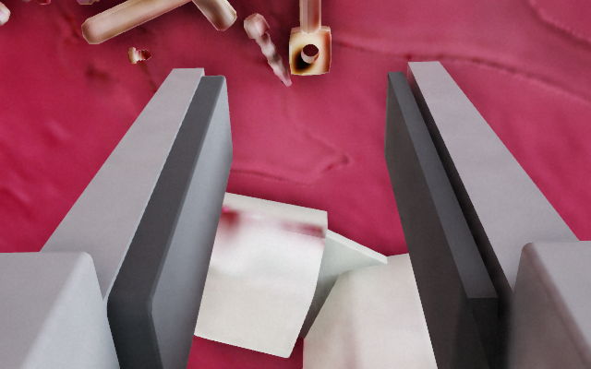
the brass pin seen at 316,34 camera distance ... 9.2cm
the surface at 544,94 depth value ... 10.1cm
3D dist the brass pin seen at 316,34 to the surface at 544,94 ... 4.1cm
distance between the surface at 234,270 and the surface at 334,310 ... 2.2cm
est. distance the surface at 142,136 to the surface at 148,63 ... 4.1cm
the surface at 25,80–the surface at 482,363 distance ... 8.9cm
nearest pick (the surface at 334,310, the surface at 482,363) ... the surface at 482,363
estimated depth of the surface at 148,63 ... 9.9cm
